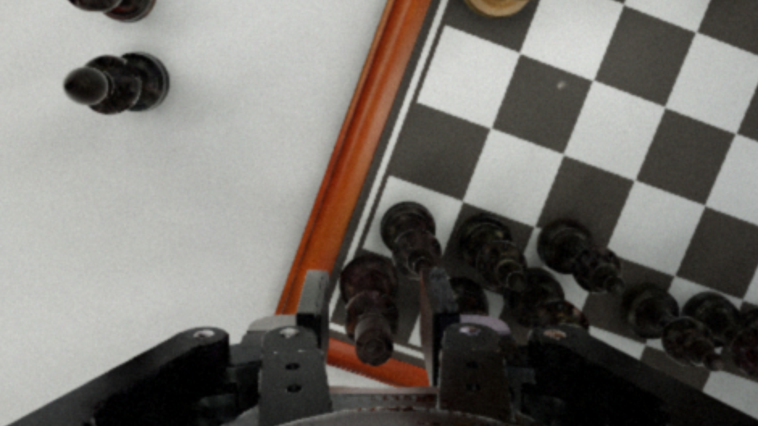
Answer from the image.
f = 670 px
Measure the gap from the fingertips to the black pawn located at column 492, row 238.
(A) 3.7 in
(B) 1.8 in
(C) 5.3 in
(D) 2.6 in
C
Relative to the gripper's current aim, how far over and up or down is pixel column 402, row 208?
0.6 in to the right, 0.1 in up
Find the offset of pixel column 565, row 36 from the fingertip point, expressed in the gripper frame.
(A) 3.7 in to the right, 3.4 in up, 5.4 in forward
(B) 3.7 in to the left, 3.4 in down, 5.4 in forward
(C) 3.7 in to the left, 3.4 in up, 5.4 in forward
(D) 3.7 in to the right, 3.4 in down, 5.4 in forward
A
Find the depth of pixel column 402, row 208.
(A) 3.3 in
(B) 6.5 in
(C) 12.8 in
C
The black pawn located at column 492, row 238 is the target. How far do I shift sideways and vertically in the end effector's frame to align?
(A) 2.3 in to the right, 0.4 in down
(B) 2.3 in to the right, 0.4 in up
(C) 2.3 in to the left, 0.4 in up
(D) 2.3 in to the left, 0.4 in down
A
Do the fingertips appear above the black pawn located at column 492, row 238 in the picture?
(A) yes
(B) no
B
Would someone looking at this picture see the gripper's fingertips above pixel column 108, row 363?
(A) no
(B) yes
B
